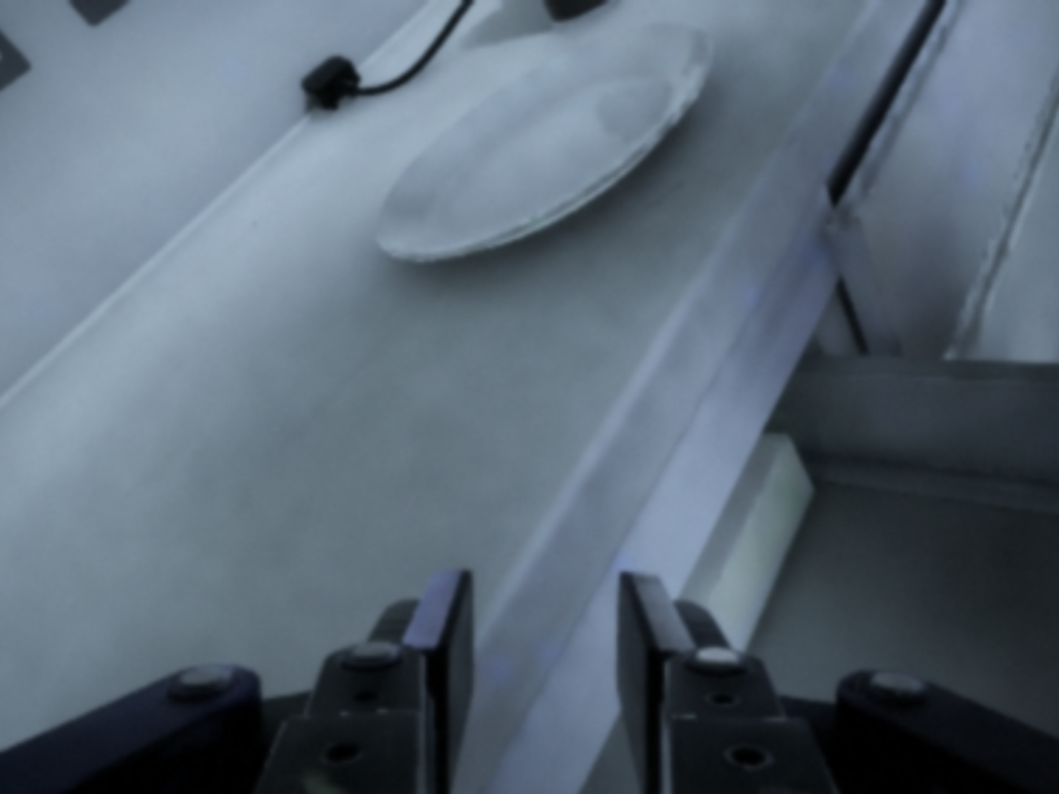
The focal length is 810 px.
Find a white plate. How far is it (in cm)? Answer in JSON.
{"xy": [466, 178], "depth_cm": 45.3}
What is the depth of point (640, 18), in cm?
51.2
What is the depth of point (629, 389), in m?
0.263
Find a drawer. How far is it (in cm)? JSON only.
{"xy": [888, 246], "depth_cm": 40.7}
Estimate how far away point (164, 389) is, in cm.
47.4
